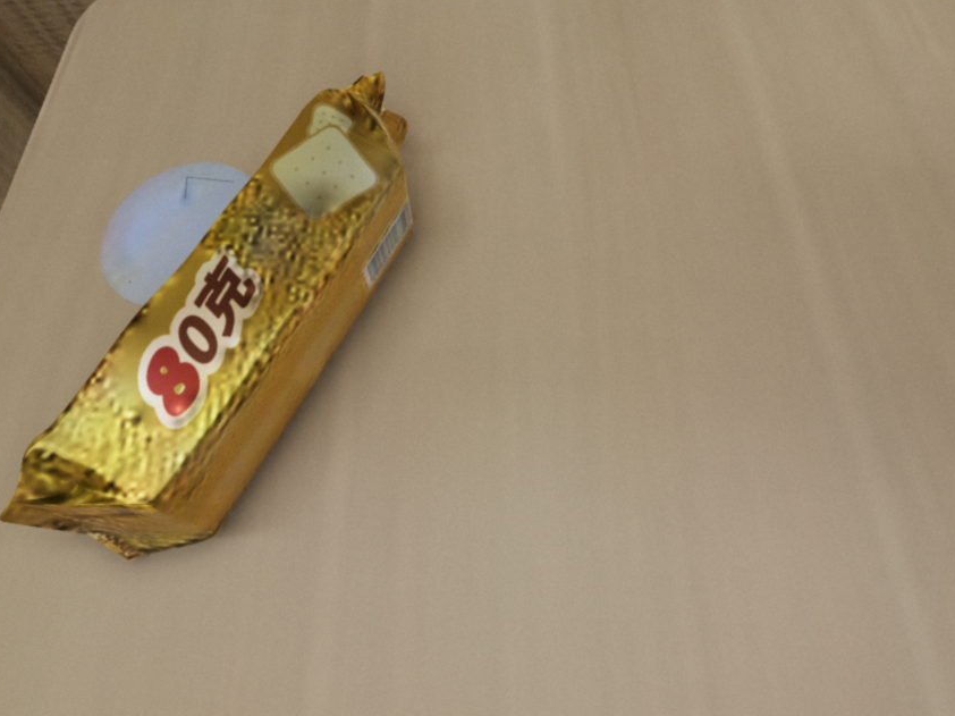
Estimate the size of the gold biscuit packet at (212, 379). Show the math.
Physical size: about 16.4 cm
Opposite edges: (86, 534), (401, 147)
Apparent size = sqrt((401 - 86)^2 + (534 - 147)^2) = 499 px
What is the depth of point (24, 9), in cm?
84.8
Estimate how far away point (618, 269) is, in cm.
26.0
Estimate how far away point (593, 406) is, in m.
0.235
